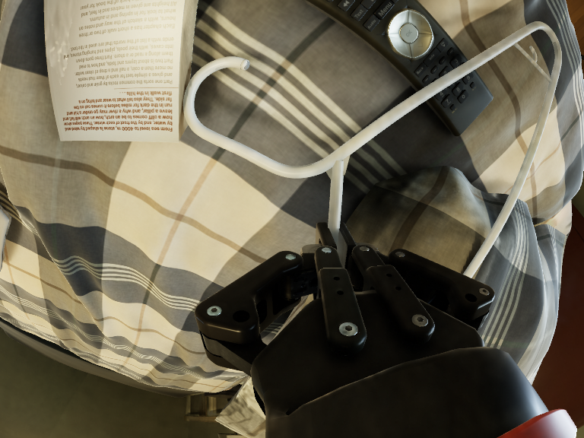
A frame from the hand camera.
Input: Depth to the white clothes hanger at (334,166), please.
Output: around 14.6 cm
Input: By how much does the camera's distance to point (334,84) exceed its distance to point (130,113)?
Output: around 3.1 cm
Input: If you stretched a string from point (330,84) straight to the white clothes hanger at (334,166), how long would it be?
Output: around 6.9 cm
